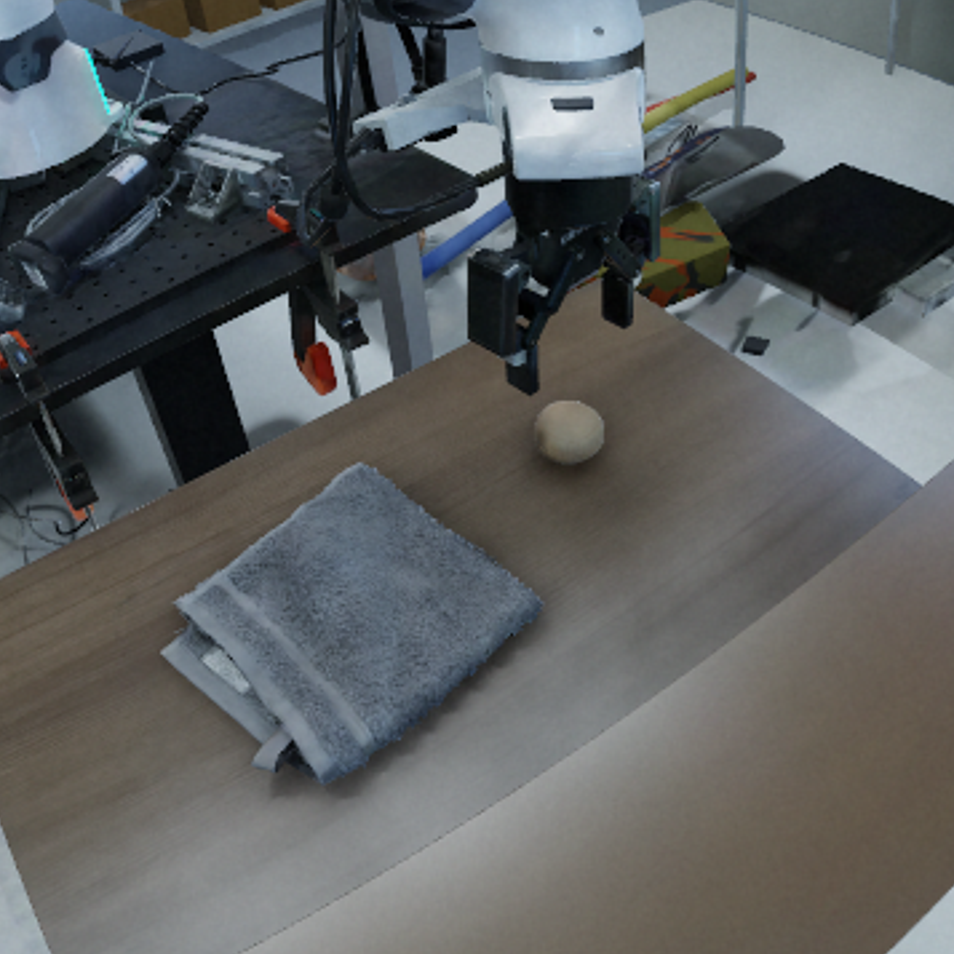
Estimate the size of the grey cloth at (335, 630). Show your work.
Physical span ~ 17.8 cm
Edge pixels: (231, 715), (454, 534)
Span in pixels = sqrt((454 - 231)**2 + (715 - 534)**2) = 287 px
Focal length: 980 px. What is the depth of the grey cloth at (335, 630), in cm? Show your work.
Depth = focal length * physical span / span in pixels = 980 * 17.8 / 287 = 60.8 cm
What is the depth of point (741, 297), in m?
1.903
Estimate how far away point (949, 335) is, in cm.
171.0
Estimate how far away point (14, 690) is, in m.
0.610
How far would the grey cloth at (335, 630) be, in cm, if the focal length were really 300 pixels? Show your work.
Depth = focal length * physical span / span in pixels = 300 * 17.8 / 287 = 18.6 cm
